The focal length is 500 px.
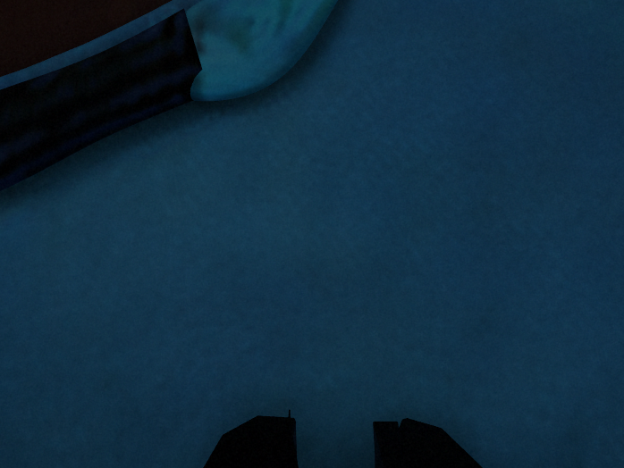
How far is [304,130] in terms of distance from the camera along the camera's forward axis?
116 mm

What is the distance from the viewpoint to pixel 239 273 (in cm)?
10.7

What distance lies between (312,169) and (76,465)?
77mm

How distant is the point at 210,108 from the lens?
0.380 feet

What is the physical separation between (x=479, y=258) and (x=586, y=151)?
0.038 m

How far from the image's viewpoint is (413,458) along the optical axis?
0.069 metres

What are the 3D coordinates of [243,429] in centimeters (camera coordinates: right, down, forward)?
(-1.1, 3.0, 7.7)

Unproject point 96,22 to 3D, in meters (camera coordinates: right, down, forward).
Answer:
(-0.053, -0.052, 0.123)

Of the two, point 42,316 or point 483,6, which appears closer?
point 42,316

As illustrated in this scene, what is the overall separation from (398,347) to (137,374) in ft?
0.177

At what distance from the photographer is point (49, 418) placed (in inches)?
3.87

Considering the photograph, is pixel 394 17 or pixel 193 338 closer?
pixel 193 338

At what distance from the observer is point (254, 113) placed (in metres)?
0.116

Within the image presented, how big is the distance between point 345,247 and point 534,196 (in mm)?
45

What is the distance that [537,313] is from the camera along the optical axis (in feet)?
0.354

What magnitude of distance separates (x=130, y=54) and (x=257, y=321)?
0.064m

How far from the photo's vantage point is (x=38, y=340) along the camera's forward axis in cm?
10.2

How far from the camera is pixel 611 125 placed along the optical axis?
120 mm

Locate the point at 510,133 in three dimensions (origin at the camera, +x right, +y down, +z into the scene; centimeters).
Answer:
(4.6, -2.4, 11.8)

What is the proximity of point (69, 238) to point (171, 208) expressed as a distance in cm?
2.2
